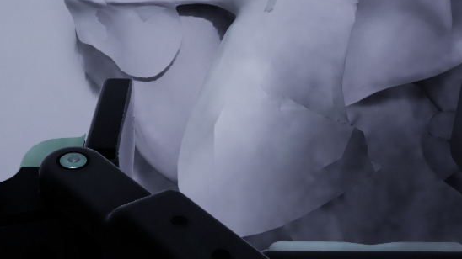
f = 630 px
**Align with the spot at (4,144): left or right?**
left

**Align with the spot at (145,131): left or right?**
left

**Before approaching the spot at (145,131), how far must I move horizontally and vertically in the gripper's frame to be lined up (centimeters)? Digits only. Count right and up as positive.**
-4.2, -4.0

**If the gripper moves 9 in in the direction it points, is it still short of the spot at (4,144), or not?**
No

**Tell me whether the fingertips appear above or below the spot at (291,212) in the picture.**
Above

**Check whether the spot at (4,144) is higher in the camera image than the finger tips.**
No

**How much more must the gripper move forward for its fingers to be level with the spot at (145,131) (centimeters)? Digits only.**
5.3

